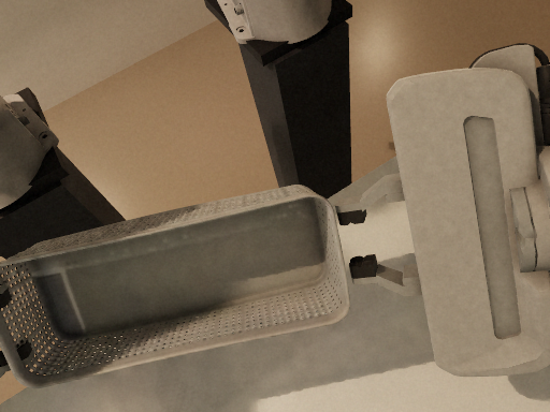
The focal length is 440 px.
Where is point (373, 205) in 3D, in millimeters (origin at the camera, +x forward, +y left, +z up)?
(520, -117, 1)

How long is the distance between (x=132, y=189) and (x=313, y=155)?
0.89 meters

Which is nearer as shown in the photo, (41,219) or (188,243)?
(188,243)

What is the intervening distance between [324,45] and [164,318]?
0.52 metres

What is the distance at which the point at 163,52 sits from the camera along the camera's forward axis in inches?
76.37

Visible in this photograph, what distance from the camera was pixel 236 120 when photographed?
5.441ft

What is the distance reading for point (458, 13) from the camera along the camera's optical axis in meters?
1.76

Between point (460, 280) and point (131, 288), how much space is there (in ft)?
0.82

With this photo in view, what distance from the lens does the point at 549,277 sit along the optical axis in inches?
10.10

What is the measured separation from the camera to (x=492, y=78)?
23.5cm

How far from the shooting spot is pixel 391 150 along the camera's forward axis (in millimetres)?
1474

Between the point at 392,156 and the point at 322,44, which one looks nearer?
the point at 322,44

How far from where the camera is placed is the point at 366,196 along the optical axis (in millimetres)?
285

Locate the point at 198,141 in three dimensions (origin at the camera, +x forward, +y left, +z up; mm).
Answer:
(1637, 288, 244)

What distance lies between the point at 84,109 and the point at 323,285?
176.0 cm

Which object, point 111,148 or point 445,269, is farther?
point 111,148

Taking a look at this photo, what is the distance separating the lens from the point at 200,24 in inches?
78.75

